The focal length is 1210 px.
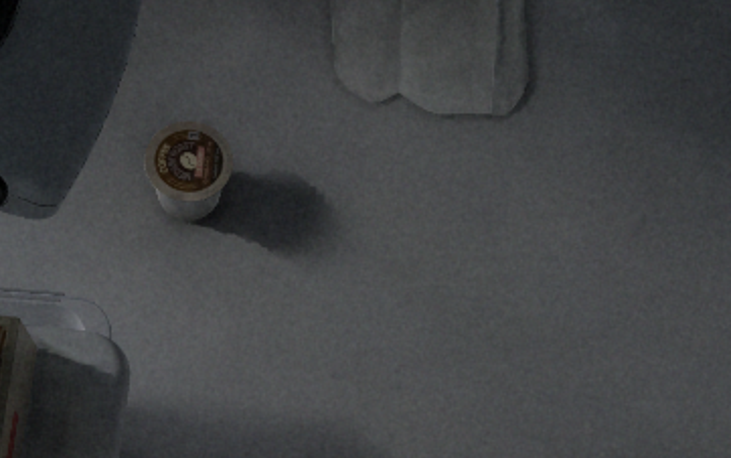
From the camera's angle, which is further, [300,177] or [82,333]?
[300,177]

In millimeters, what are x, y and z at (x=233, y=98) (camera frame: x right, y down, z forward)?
(-82, -81, 760)

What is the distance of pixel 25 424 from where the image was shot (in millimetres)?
542

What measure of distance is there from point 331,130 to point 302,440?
19.7cm

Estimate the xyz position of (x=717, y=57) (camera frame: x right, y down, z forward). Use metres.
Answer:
(0.236, -0.114, 0.822)

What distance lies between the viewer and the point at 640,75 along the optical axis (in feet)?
2.653

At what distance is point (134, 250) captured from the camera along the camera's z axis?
2.343 feet

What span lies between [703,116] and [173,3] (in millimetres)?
353

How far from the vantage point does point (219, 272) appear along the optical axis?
71.7 cm

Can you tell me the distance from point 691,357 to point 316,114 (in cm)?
27.5

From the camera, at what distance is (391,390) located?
704 millimetres

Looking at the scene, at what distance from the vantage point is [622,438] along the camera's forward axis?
71.3cm

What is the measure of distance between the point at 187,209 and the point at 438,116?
17.6 centimetres

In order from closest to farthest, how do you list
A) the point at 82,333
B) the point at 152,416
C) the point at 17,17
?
the point at 17,17
the point at 82,333
the point at 152,416

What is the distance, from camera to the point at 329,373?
703 millimetres

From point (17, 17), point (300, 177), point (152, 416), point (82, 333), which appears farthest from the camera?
point (300, 177)

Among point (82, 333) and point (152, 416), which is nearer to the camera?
point (82, 333)

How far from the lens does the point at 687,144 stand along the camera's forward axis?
794 mm

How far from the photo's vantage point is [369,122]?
0.768m

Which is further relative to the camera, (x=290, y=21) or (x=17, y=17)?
(x=290, y=21)

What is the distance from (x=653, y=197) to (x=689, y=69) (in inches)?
3.93

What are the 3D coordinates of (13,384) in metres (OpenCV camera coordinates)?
(-0.145, 0.064, 0.497)

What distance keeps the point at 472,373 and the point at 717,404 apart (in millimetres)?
151
